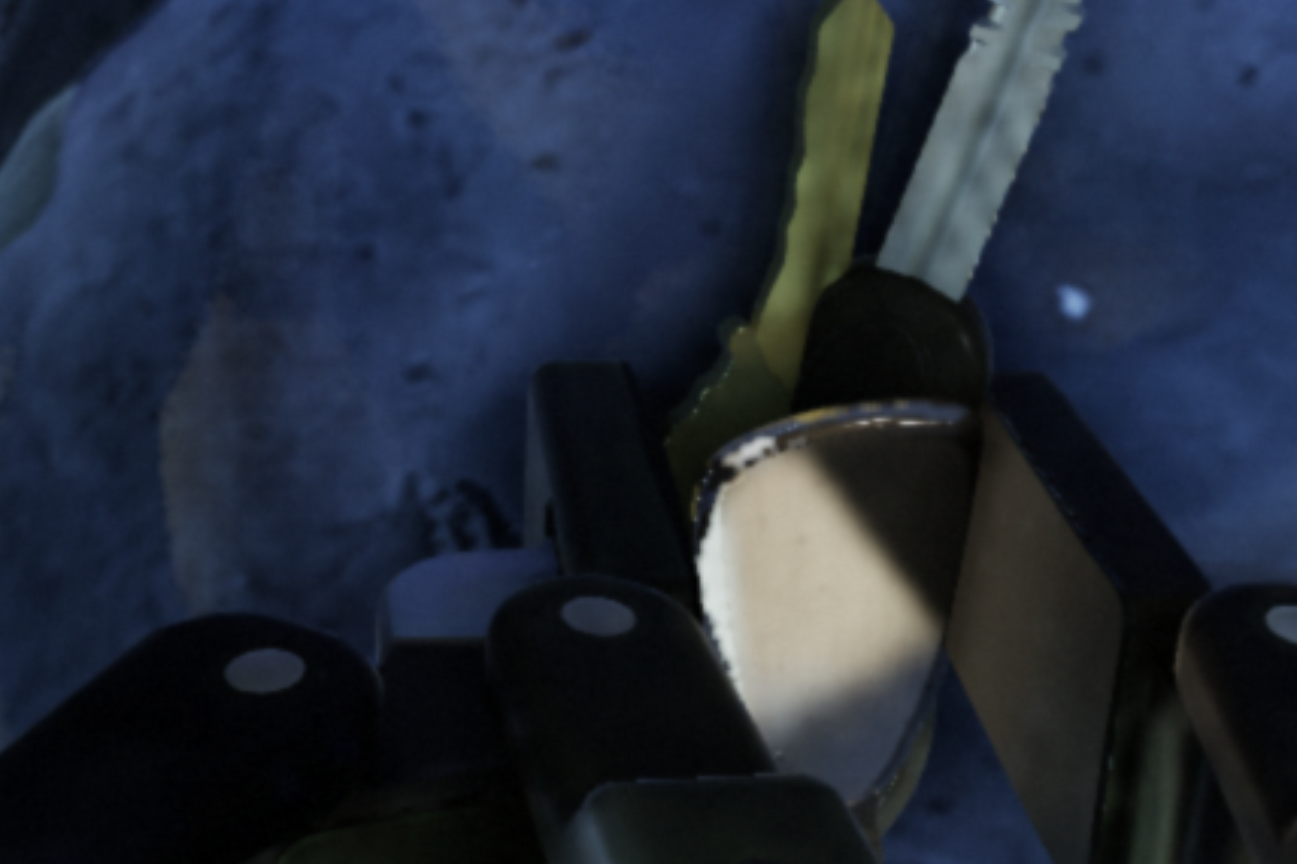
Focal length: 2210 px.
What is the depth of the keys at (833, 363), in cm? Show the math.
True size ~ 1.9 cm
Opposite edges: (718, 338), (981, 397)
Apparent size = sqrt((981 - 718)**2 + (397 - 338)**2) = 270 px
Depth = focal length * true size / apparent size = 2210 * 1.9 / 270 = 15.6 cm
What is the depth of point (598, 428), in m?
0.151
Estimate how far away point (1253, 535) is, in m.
0.175
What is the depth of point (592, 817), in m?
0.097
